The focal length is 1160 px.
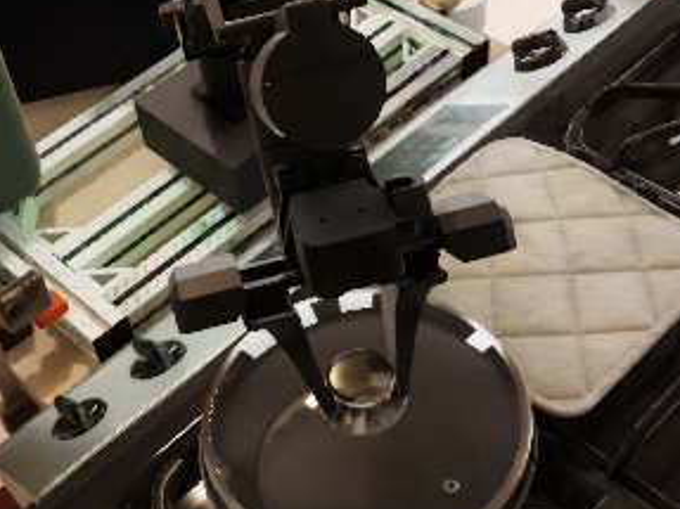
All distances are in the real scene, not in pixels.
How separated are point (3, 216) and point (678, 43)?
61.7cm

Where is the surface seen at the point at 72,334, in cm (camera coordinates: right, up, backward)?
(-23.4, -7.0, -99.7)

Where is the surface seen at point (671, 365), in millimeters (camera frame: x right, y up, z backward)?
(236, -80, -843)

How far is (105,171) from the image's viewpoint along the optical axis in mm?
1152

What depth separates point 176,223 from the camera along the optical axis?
42.80 inches

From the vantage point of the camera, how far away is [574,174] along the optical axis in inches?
33.74

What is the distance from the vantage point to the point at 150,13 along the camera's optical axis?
1174mm

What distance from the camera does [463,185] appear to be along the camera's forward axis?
2.844ft

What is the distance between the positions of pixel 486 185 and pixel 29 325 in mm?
422

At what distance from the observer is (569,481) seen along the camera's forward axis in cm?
78.5

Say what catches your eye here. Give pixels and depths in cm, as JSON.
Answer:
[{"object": "stove knob", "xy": [524, 55], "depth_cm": 108.1}]

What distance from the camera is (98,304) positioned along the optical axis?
98.8 cm

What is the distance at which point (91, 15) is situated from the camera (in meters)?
1.16
